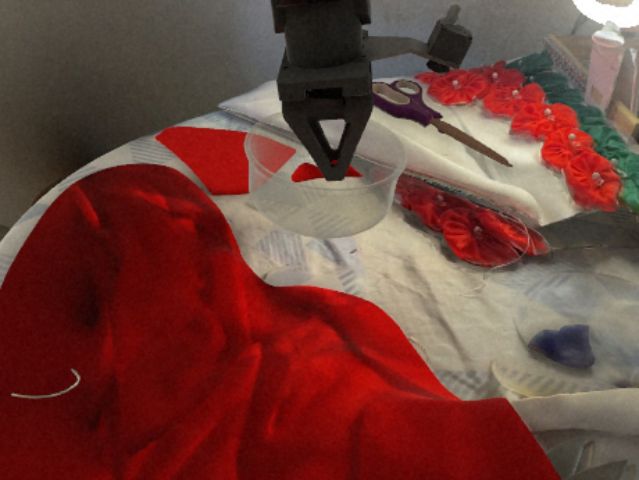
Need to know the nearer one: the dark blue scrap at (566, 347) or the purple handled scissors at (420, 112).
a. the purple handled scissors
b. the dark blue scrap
b
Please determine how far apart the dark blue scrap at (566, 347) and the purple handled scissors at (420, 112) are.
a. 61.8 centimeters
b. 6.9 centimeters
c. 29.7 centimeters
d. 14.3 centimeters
c
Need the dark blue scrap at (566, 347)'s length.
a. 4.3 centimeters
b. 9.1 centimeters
a
